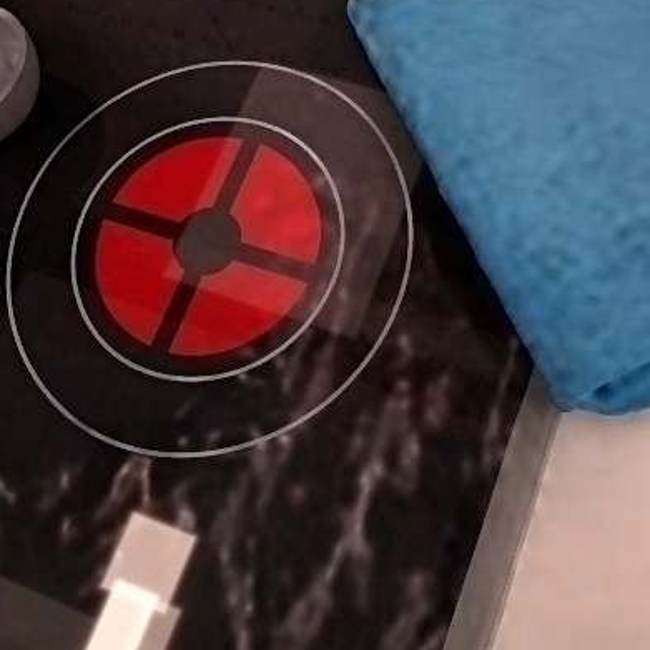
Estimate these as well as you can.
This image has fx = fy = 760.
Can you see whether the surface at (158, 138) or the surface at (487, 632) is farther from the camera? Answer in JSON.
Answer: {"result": "surface at (158, 138)"}
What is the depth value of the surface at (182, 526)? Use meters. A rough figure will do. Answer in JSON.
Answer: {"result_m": 0.15}
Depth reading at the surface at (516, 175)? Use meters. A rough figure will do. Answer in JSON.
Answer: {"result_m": 0.15}
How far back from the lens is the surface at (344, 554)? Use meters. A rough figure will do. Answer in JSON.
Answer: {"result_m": 0.14}
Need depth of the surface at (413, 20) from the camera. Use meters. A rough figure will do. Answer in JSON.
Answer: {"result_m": 0.16}
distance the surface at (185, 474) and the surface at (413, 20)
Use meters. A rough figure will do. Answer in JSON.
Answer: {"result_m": 0.11}
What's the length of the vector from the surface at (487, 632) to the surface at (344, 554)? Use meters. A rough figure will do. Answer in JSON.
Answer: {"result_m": 0.03}
